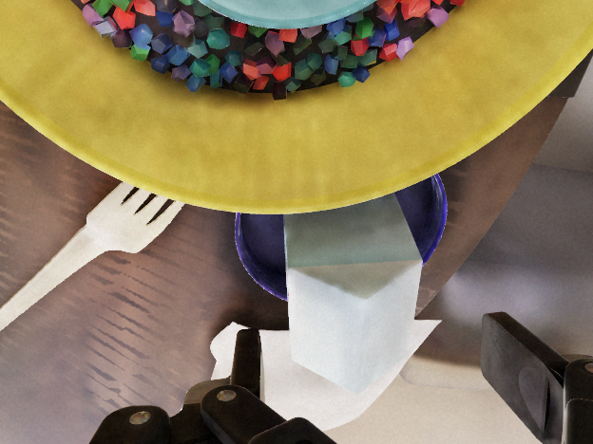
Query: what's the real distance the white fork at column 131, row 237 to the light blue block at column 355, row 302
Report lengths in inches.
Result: Just about 4.1 inches.
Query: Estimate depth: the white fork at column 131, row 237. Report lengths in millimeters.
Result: Maybe 219 millimeters.
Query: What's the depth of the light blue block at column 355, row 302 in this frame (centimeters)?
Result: 17.0 centimeters.
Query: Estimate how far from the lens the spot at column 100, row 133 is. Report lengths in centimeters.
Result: 14.4 centimeters or so.
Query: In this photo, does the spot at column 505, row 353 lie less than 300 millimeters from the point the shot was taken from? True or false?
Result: True.
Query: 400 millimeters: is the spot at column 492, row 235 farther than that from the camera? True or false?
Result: True.
